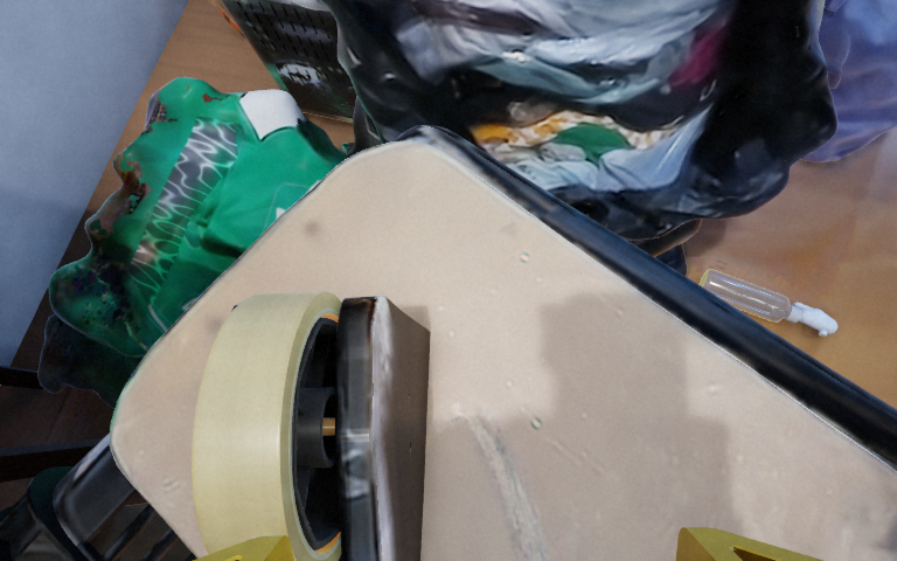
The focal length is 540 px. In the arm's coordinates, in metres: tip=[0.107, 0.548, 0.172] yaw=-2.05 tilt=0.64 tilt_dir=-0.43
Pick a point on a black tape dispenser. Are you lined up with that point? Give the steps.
Black tape dispenser: pixel (373, 383)
Where the gripper would land if lowered vertically: (490, 482)
Offset right in the picture ≈ -0.037 m
Offset up in the picture ≈ 0.036 m
Picture right, in the arm's axes = (cos(yaw), sin(yaw)) = (cos(-2.05), sin(-2.05)) = (-0.461, -0.887)
Picture up, in the arm's axes = (-sin(yaw), cos(yaw)) = (0.887, -0.461)
Move = offset right × picture right + offset up × picture up = -0.037 × (-0.461, -0.887) + 0.036 × (0.887, -0.461) = (0.049, 0.016) m
Target = tip + move = (0.107, 0.548) + (0.049, 0.016) = (0.156, 0.564) m
Distance to move = √(0.049² + 0.016²) = 0.052 m
Lined up (within 0.02 m)? 0.052 ≥ 0.02, so no
